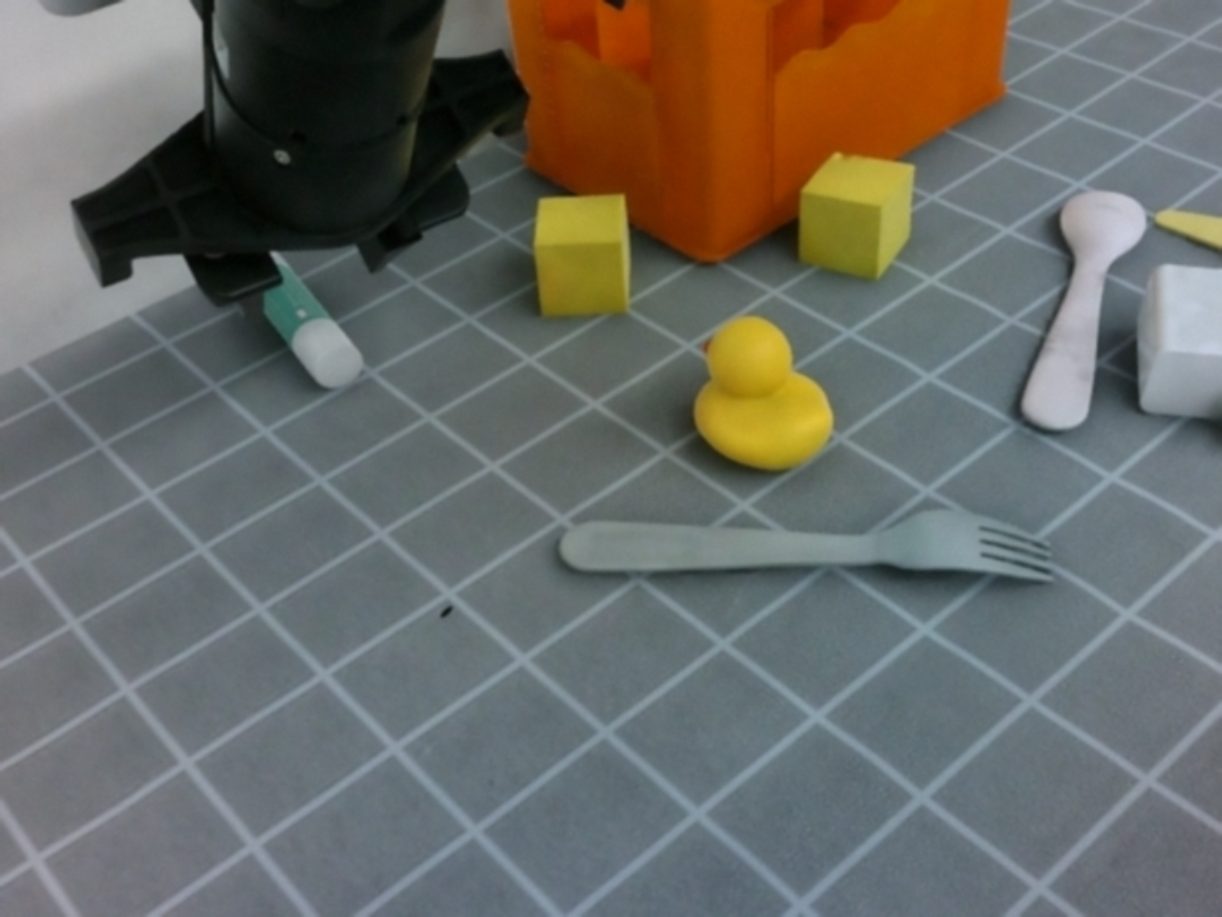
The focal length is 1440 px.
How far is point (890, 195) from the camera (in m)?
0.555
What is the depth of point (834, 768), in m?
0.401
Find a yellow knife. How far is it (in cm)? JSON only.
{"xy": [1184, 222], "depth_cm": 58.1}
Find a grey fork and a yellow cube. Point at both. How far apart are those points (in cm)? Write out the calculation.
Grey fork: at (907, 550), depth ~ 44.7 cm
Yellow cube: at (837, 225), depth ~ 56.5 cm
Offset across the image ~ 12.0 cm
Depth offset = 56.5 - 44.7 = 11.8 cm
Straight-line distance = sqrt(offset across the image**2 + depth offset**2) = sqrt(12.0**2 + 11.8**2) = 16.8 cm
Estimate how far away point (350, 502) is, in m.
0.501
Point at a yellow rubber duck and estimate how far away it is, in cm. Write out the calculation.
Pixel: (748, 387)
Edge pixels: (710, 339), (798, 464)
Apparent span = sqrt((798 - 710)**2 + (464 - 339)**2) = 153 px
Physical span ~ 5.2 cm
Depth = focal length * physical span / apparent span = 1440 * 5.2 / 153 = 48.9 cm
